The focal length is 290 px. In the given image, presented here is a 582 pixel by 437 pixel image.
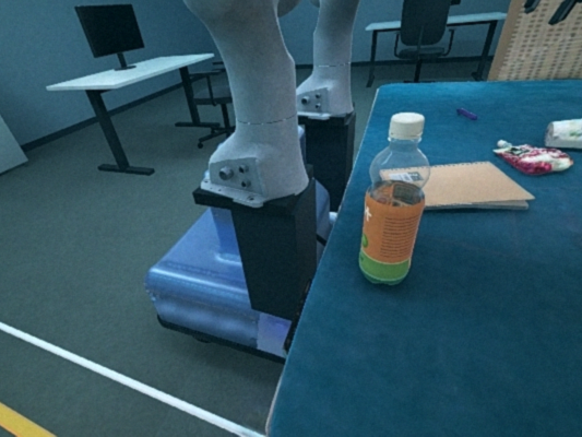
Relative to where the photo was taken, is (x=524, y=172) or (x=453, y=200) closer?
(x=453, y=200)

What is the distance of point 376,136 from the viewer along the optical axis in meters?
0.826

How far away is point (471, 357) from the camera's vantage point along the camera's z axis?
31.7 cm

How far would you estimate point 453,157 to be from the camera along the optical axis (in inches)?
27.10

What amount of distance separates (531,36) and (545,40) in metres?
0.048

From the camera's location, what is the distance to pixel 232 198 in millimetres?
554

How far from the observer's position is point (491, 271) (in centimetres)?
41.1

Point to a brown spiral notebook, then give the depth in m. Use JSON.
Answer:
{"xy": [442, 191], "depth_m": 0.546}

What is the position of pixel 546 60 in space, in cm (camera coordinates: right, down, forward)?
(91.6, -57.0, 112.8)

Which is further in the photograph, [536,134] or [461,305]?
[536,134]

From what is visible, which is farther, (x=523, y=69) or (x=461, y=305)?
(x=523, y=69)

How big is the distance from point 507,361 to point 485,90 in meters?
1.107

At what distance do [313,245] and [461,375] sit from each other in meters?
0.453

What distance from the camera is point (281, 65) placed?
1.439ft

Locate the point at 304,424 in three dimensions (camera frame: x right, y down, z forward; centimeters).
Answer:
(1.1, 18.8, 27.1)

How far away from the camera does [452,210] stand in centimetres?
52.7

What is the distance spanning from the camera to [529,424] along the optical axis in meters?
0.268

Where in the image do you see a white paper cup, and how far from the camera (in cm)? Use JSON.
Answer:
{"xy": [565, 136], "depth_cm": 66.1}

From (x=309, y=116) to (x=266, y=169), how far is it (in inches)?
19.23

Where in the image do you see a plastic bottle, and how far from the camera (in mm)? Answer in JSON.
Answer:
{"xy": [389, 229], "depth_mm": 335}
